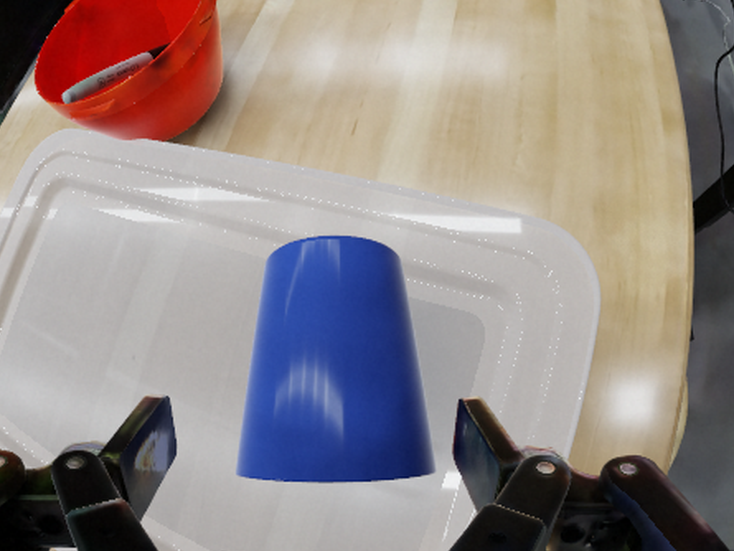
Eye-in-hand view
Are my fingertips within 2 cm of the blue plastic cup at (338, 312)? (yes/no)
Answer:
No.
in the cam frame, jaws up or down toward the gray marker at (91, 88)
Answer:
Up.
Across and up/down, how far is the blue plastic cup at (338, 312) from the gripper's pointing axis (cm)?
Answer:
0.9 cm to the right and 2.4 cm up.
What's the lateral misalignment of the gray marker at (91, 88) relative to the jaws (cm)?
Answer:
13.8 cm to the left.
